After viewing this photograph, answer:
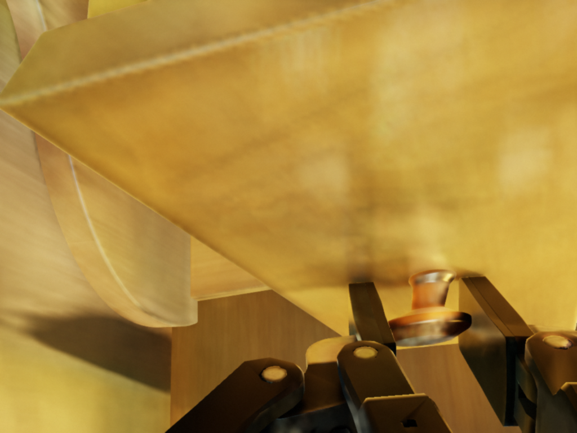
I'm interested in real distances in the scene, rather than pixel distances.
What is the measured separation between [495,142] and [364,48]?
1.35 inches

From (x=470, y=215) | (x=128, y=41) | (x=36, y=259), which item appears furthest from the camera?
(x=36, y=259)

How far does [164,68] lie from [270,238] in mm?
62

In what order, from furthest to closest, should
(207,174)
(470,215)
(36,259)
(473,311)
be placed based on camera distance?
(36,259), (473,311), (470,215), (207,174)

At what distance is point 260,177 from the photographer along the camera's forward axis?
0.109m

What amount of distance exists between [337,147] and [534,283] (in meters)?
0.101

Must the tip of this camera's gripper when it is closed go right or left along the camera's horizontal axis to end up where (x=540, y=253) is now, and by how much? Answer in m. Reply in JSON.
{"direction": "right", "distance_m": 0.026}

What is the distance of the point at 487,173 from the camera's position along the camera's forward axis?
11.0 cm

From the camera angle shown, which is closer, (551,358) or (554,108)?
(554,108)

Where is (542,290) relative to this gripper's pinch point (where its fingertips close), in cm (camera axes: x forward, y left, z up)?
(1.2, -3.9, 0.5)

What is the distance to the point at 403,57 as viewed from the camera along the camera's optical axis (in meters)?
0.079

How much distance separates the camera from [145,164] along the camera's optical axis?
0.337ft

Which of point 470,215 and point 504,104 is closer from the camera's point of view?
point 504,104

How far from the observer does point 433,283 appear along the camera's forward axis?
0.160 m

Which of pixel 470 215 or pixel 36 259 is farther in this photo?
pixel 36 259

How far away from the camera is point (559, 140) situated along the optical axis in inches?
3.96

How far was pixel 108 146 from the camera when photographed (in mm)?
97

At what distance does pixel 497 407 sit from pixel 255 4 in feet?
0.349

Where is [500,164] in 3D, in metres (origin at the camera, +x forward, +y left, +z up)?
(0.107, -0.036, 0.009)

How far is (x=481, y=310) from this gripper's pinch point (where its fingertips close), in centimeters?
2.5

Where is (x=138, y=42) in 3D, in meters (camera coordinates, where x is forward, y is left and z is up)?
(0.082, 0.019, 0.023)

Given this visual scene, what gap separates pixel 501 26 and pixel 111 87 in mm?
49

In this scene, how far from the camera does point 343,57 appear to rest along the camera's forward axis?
0.079 metres

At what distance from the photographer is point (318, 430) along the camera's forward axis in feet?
0.386

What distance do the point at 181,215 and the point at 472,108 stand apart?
59 millimetres

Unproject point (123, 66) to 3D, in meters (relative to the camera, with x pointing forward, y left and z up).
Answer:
(0.080, 0.021, 0.019)

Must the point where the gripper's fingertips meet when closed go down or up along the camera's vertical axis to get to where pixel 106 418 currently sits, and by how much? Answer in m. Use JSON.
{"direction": "down", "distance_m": 0.083}
